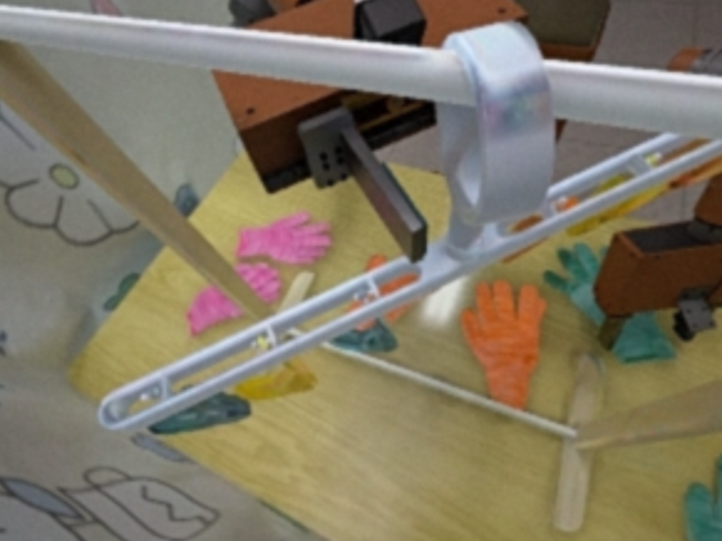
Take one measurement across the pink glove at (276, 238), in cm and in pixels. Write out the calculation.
Real size ≈ 16.9 cm
Edges: (238, 238), (332, 238)
Size in the image = 332 - 238 = 94 px
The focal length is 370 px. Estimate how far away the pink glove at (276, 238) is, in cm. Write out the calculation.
Distance = focal length * real size / size in the image = 370 * 16.9 / 94 = 66.5 cm
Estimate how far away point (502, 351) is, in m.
0.51
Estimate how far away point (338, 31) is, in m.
0.20
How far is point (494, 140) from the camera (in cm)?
9.5
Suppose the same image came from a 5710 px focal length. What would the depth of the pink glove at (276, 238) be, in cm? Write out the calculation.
Distance = focal length * real size / size in the image = 5710 * 16.9 / 94 = 1026.6 cm
